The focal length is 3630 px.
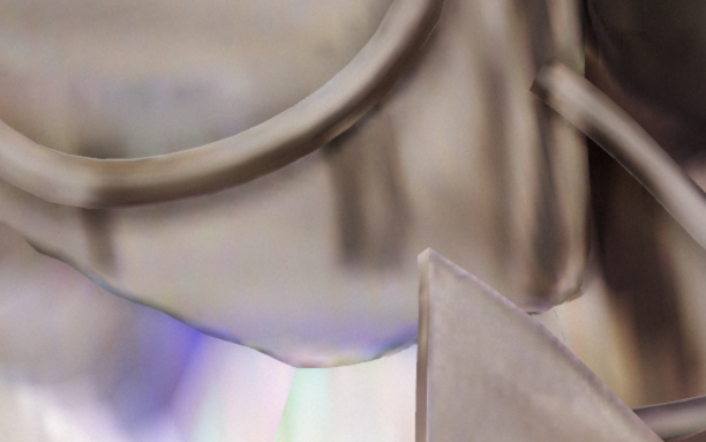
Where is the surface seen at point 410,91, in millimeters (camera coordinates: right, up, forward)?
(7, 16, 449)

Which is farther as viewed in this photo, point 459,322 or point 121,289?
point 121,289

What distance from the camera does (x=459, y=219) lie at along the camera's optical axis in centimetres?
44.5

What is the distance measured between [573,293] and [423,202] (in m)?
0.022

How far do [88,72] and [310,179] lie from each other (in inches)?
1.29

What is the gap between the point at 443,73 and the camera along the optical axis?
0.449 m

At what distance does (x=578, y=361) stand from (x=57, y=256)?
0.083 meters

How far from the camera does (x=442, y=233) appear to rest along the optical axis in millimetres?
446

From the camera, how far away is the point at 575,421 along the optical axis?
1.300 feet

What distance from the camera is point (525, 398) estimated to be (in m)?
0.394

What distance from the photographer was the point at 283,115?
1.445ft

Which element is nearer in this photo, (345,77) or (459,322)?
(459,322)

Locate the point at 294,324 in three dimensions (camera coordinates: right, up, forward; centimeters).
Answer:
(-0.7, -1.3, 44.7)

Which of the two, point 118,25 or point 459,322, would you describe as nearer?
point 459,322

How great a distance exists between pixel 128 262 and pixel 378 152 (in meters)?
0.034

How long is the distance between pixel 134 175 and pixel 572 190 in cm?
5.3

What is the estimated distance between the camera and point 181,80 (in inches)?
18.00

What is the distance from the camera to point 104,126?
45.5 cm

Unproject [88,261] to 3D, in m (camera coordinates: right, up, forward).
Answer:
(-0.033, -0.005, 0.450)

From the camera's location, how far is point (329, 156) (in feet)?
1.470
